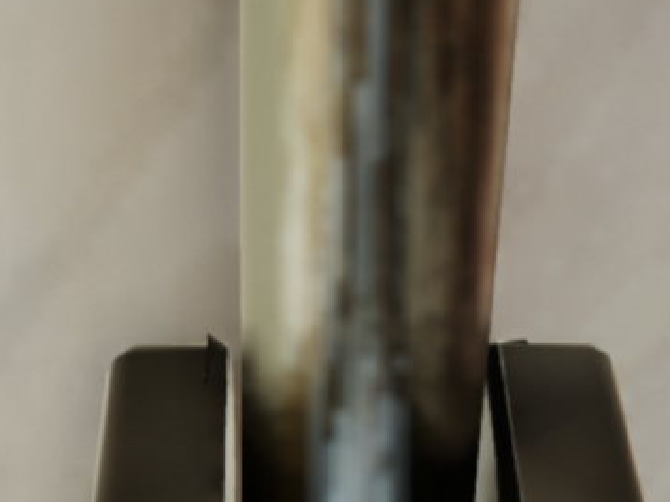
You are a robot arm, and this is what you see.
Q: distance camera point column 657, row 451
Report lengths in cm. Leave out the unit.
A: 20.3
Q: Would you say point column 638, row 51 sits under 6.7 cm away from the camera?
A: No
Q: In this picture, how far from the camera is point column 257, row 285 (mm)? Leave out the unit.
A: 95
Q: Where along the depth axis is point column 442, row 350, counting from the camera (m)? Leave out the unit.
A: 0.095
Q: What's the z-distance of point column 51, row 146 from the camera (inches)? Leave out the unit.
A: 4.6
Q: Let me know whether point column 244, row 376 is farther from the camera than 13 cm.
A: No
